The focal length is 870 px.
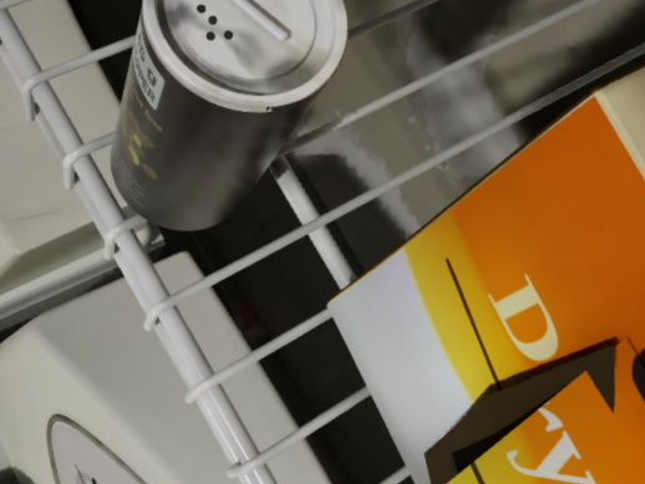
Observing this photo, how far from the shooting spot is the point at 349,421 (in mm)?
1197

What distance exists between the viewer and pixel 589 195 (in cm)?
14.4

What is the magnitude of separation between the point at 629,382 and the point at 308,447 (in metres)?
0.29

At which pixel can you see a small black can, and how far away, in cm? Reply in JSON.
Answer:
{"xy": [191, 137], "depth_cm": 18.4}

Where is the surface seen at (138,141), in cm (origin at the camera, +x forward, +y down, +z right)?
(20.4, -2.4, -4.3)

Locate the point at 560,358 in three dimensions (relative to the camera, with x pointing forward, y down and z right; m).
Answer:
(0.167, 0.022, 0.046)

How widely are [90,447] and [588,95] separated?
1.186 feet

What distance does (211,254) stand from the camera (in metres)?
1.33

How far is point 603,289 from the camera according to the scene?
150 mm

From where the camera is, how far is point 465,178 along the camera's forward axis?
0.67 meters

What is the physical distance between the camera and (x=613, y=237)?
14.4 cm

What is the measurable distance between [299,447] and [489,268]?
27.1cm

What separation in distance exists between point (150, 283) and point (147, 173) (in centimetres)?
4.3

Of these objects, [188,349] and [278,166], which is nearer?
[188,349]

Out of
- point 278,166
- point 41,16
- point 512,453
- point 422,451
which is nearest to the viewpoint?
point 512,453

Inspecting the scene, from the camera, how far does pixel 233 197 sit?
22.5 cm

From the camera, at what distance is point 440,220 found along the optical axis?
0.18 meters

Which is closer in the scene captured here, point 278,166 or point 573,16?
point 278,166
